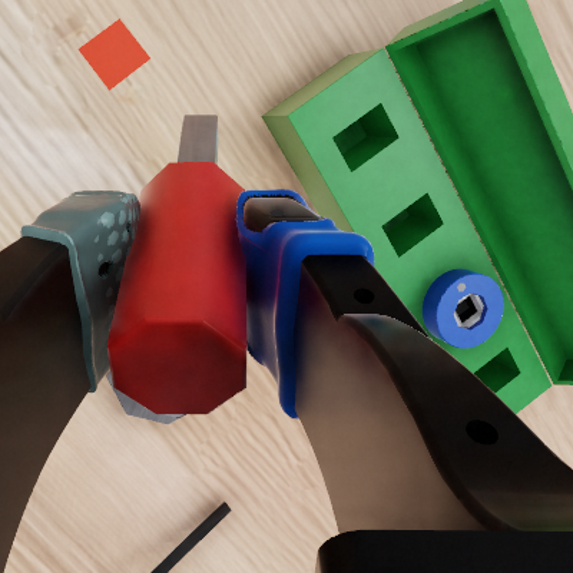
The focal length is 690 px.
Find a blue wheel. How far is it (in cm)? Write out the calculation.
Location: (469, 311)
Opposite edges: (428, 290), (498, 325)
Size in pixels = sqrt((498 - 428)^2 + (325 - 290)^2) = 78 px
Actual size: about 3.4 cm
Depth = focal length * actual size / size in pixels = 690 * 3.4 / 78 = 30.1 cm
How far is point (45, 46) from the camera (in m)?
0.258
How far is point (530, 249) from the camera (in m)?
0.299
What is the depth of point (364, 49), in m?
0.292
